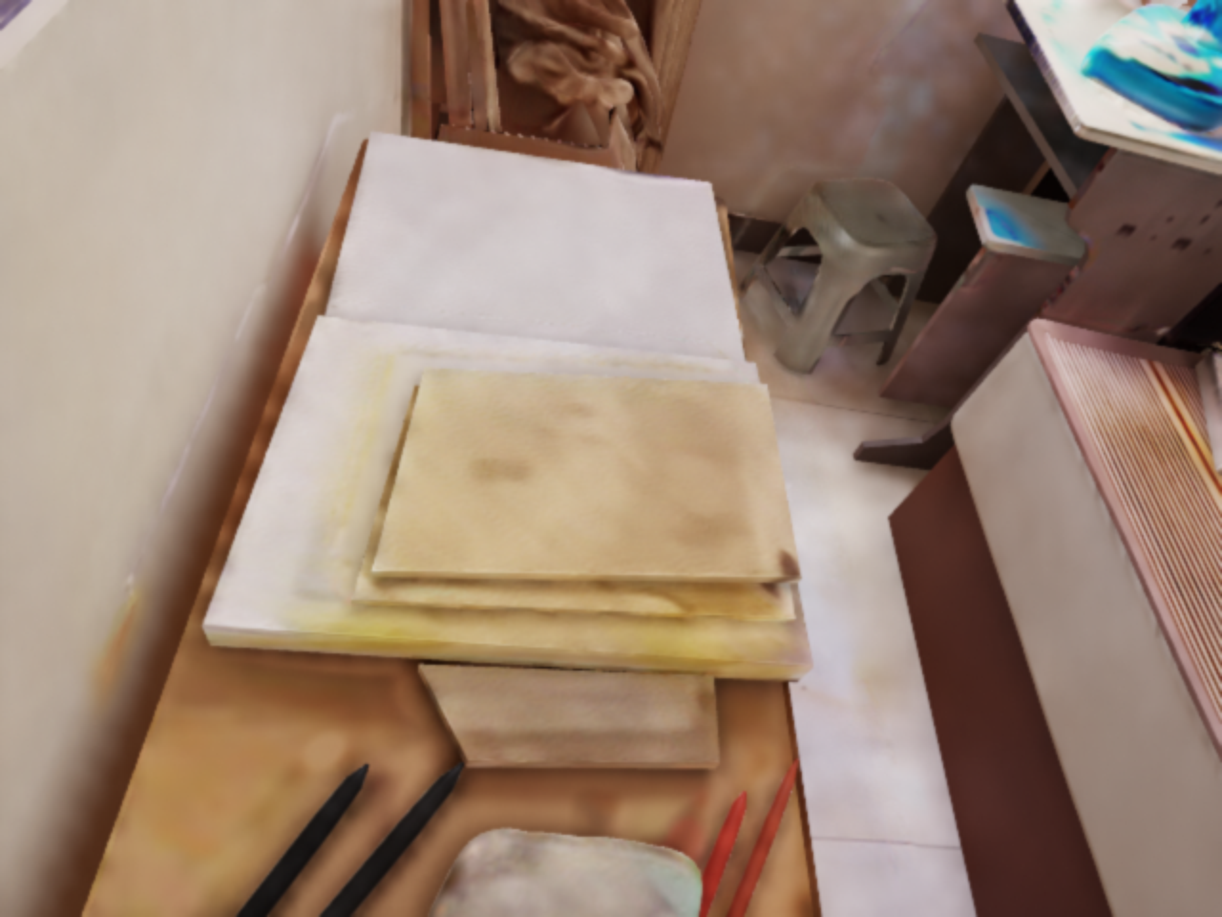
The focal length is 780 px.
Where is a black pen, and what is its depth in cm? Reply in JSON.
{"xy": [390, 849], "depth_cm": 31.2}
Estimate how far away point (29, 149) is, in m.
0.247
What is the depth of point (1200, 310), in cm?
117.7
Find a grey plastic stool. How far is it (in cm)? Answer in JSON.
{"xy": [846, 237], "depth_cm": 141.4}
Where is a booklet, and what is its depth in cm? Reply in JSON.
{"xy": [655, 493], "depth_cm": 41.8}
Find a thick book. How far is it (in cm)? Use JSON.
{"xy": [356, 390], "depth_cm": 42.9}
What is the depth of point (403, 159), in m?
0.587
